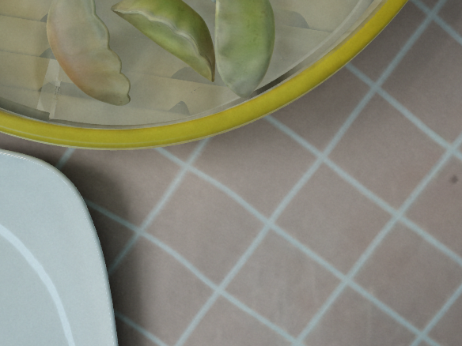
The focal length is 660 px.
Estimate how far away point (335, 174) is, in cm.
30.5
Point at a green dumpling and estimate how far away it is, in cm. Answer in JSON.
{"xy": [162, 15], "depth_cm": 23.6}
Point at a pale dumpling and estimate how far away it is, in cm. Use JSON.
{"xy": [66, 33], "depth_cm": 23.7}
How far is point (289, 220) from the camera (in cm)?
30.9
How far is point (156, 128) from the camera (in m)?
0.228
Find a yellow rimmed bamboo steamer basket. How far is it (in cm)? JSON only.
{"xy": [290, 92], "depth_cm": 22.6}
